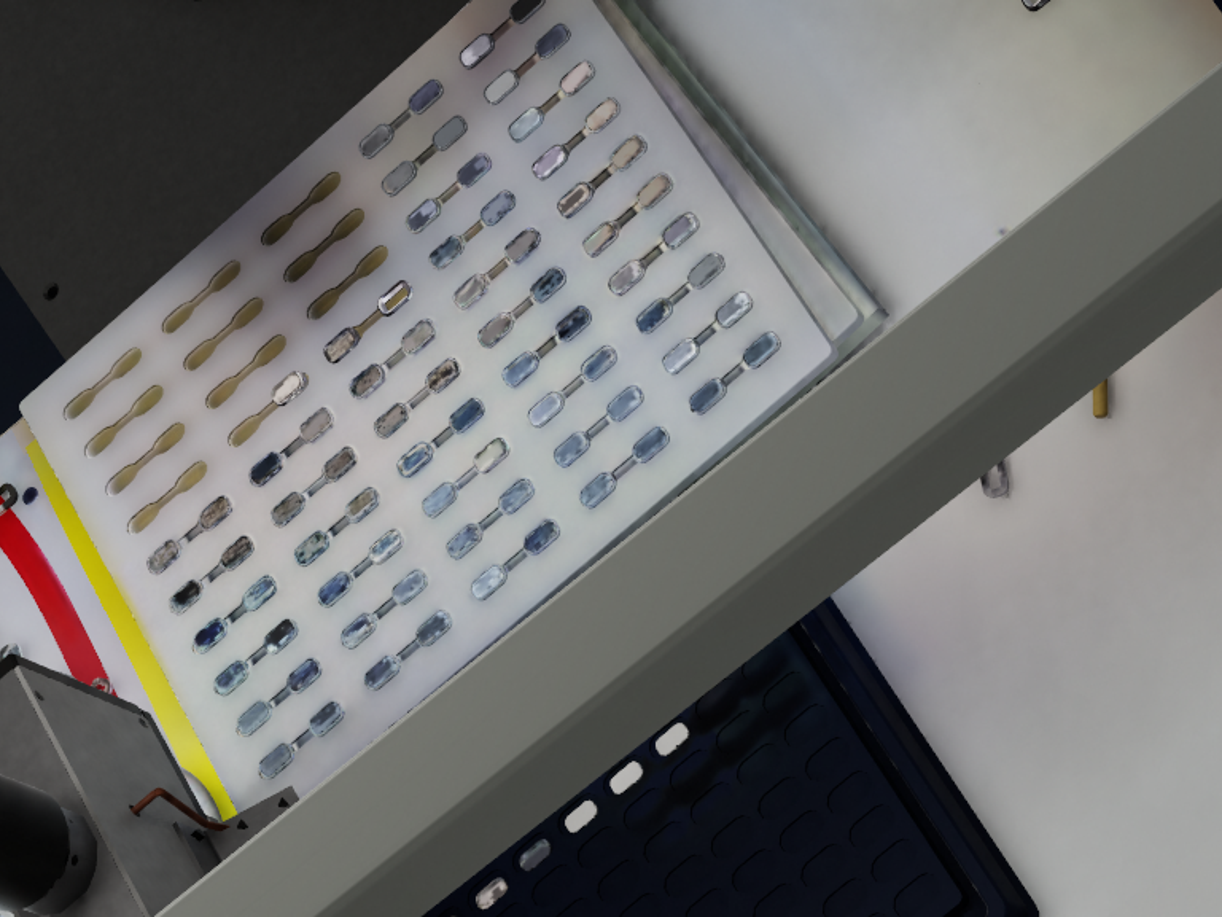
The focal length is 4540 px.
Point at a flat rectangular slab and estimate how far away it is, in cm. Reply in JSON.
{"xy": [307, 537], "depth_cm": 170.3}
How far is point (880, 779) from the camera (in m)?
1.562
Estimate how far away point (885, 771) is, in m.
1.566
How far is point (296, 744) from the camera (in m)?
1.680
